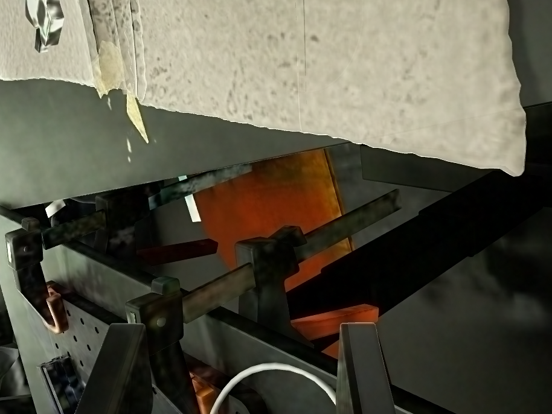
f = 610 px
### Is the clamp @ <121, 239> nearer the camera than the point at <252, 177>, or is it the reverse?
the clamp @ <121, 239>

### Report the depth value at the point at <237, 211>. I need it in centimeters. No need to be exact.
162 cm

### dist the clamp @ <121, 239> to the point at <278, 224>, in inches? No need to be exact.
38 in

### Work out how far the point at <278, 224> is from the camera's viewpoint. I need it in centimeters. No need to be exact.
151 cm

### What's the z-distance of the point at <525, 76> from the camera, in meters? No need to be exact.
0.20 m

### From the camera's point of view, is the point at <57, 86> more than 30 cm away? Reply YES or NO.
YES

